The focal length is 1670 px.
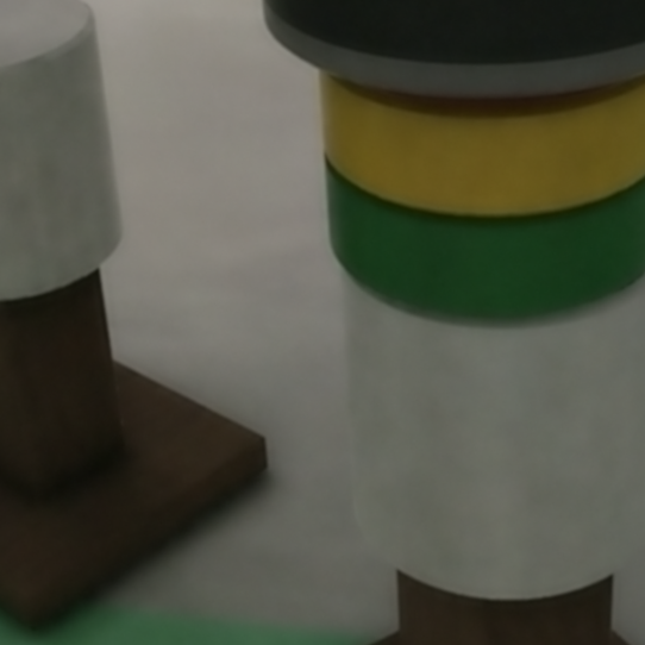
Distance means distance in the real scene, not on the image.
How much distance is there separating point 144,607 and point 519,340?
127 millimetres

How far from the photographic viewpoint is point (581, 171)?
180 millimetres

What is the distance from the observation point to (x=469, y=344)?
0.628 feet

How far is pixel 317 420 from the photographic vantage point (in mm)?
339

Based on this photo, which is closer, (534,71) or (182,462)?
(534,71)

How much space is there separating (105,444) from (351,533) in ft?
0.16

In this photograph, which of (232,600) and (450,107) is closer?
(450,107)

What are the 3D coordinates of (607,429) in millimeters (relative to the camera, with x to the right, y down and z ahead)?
(34, 13, 201)

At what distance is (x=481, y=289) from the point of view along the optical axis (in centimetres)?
18.7

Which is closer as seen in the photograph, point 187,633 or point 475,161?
point 475,161

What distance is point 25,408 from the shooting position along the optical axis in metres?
0.30

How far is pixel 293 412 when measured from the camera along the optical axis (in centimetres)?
34.2

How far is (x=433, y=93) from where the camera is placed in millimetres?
169

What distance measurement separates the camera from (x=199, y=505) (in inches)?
12.31

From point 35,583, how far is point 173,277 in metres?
0.12

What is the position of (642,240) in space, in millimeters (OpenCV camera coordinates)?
(36, -9, 191)

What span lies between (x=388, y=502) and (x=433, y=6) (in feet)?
0.24

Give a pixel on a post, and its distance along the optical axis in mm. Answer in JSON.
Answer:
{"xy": [24, 500], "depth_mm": 308}
